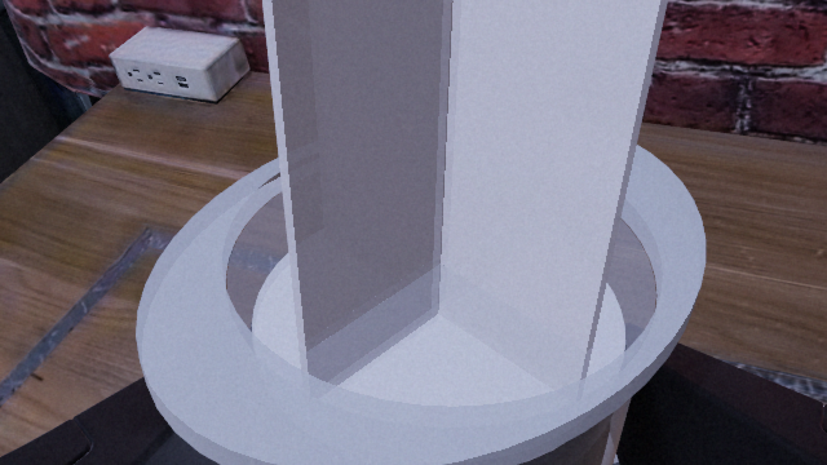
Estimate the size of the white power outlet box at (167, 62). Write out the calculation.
True size ≈ 15.7 cm
Edge pixels: (108, 56), (246, 72)
Size in pixels = √((246 − 108)² + (72 − 56)²) = 139 px
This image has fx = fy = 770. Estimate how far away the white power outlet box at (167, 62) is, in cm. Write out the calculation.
Depth = focal length × true size / size in pixels = 770 × 15.7 / 139 = 87.0 cm
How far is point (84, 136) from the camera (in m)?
0.852
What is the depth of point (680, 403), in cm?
8.6
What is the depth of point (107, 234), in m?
0.723
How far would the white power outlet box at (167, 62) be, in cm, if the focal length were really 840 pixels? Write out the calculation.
Depth = focal length × true size / size in pixels = 840 × 15.7 / 139 = 94.9 cm
